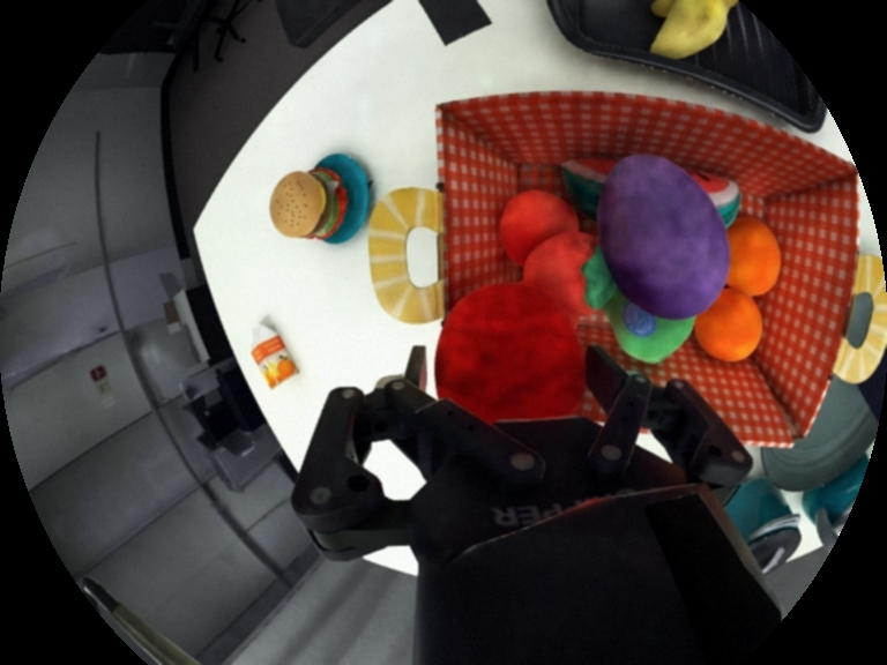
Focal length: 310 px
1. What's the remaining forward stroke to the toy burger near (x=302, y=211), in cm? Round it.
approx. 11cm
2. If you want to line up with the toy burger near (x=302, y=211), is it a left or a right move?
left
3. the move, not forward, that aims the claw at the toy juice carton near (x=271, y=368), in cm? Round it.
left: 29cm, down: 12cm
4. Which gripper-frame move puts the fingers right at pixel (x=388, y=311), in cm? Round it.
left: 7cm, up: 2cm, forward: 1cm
5. Pixel (x=379, y=345) on the left side of the tool?
yes
